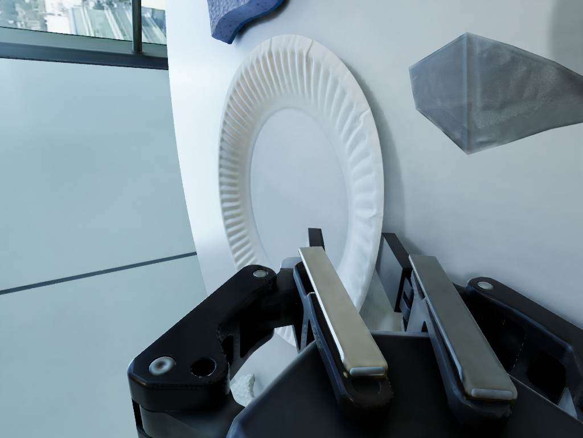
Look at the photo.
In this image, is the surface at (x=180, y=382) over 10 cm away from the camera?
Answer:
No.
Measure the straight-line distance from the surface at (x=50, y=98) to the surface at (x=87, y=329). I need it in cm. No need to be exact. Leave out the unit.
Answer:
86
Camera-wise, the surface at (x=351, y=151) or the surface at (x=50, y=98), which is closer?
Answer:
surface at (x=351, y=151)
